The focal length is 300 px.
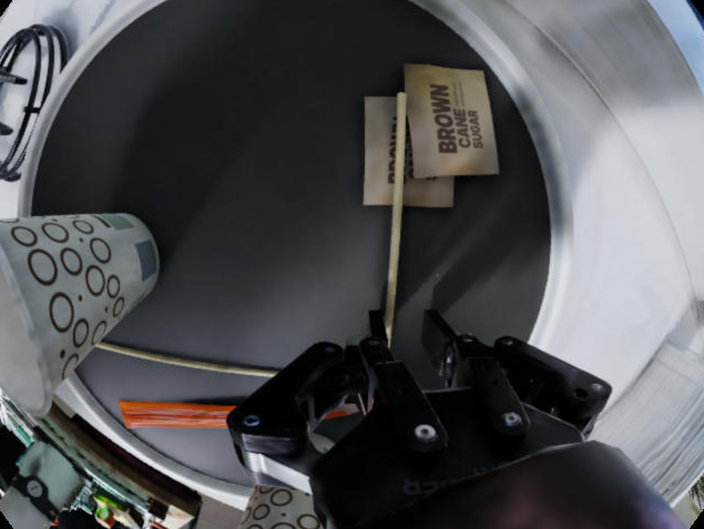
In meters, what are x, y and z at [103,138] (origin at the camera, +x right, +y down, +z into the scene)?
(-0.169, -0.086, 0.138)

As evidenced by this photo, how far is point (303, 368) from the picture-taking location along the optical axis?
9.9 cm

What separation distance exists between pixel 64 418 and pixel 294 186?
0.69m

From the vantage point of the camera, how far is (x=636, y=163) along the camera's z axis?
0.18m

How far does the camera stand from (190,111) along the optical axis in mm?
141

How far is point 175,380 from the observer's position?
186mm

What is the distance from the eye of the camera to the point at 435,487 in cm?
5.3

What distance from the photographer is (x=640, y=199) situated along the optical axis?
18.8cm

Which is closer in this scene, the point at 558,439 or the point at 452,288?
the point at 558,439

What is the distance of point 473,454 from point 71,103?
304 millimetres

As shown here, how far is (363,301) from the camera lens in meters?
0.18

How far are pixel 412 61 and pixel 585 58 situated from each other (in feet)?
0.51

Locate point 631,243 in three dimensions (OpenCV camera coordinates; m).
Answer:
(0.276, -0.021, 0.199)

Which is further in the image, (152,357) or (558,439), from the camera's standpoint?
(152,357)

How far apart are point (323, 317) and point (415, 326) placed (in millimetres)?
58

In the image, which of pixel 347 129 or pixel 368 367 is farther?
pixel 347 129

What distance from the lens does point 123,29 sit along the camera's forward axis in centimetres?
11.5
